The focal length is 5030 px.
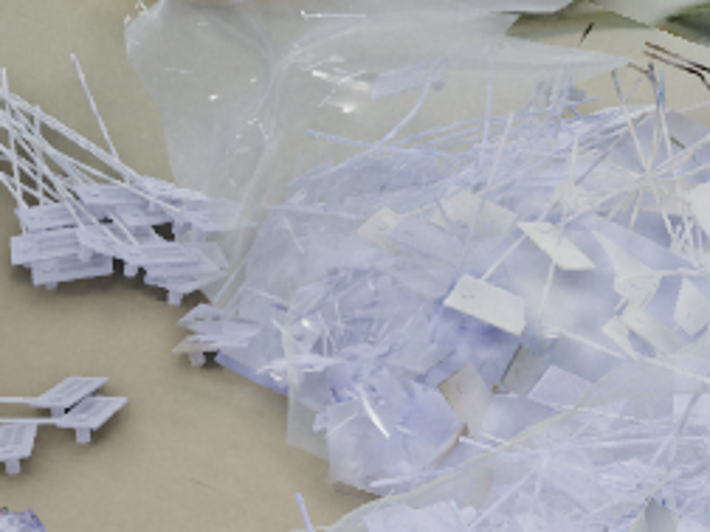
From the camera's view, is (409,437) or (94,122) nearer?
(409,437)

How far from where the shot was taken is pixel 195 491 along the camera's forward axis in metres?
2.289

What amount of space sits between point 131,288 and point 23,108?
0.145m

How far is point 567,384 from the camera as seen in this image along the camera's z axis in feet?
7.053

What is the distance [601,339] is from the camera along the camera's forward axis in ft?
7.519

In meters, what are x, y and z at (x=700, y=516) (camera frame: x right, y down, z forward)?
(0.142, 0.103, 2.066)

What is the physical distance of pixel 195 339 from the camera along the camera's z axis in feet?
7.754

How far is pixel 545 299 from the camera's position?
7.511 feet

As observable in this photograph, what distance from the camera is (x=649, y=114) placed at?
244.9 centimetres

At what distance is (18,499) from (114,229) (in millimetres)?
203

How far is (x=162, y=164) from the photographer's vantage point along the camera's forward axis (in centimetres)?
250.5

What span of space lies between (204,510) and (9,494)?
89 mm

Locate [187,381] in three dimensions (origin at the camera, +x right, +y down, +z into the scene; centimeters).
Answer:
(-7.8, 5.4, 235.7)

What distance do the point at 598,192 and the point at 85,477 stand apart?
27.5cm

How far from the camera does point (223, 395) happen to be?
2.348 metres

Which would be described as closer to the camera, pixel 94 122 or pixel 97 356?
pixel 97 356
